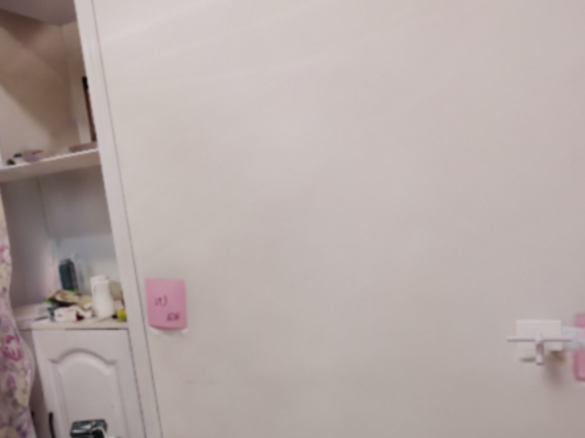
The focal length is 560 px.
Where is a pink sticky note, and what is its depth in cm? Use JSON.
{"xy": [164, 314], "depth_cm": 164.0}
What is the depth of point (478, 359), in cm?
128.7
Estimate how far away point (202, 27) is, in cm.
142.0
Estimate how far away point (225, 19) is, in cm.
139.0
